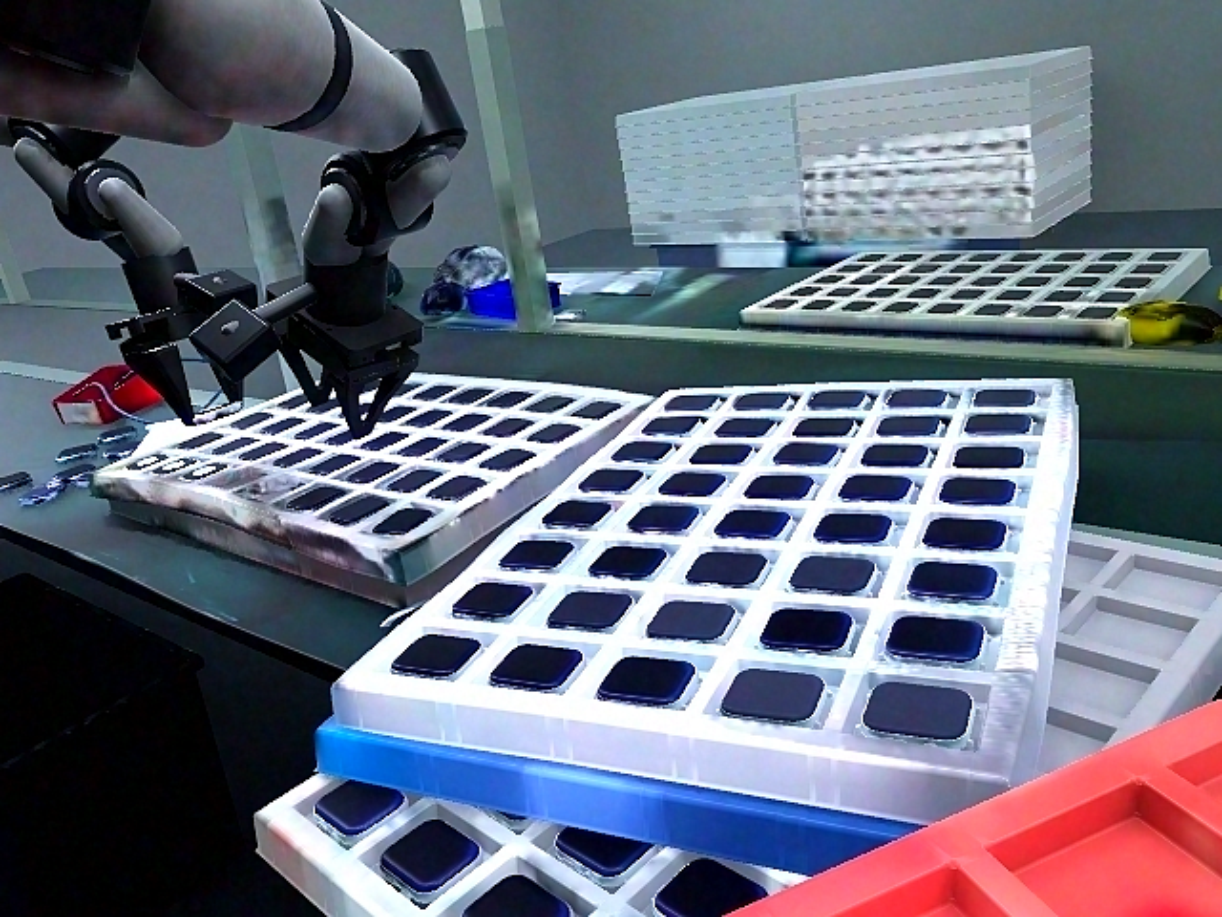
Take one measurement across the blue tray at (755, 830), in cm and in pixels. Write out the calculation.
Actual span ≈ 2.9 cm
Edges: (610, 834), (621, 774)
Apparent span = √((621 − 610)² + (834 − 774)²) = 61 px
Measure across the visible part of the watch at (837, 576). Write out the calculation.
Actual span ≈ 4.4 cm
Edges: (792, 573), (876, 579)
Apparent span = √((876 − 792)² + (579 − 573)²) = 84 px
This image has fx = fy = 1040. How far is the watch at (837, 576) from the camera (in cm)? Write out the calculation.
Depth = focal length × actual span ÷ apparent span = 1040 × 4.4 ÷ 84 = 54.5 cm
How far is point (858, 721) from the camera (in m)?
0.456
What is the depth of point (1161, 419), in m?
0.879
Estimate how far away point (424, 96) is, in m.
0.599
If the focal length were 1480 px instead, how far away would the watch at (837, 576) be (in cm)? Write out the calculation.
Depth = focal length × actual span ÷ apparent span = 1480 × 4.4 ÷ 84 = 77.5 cm
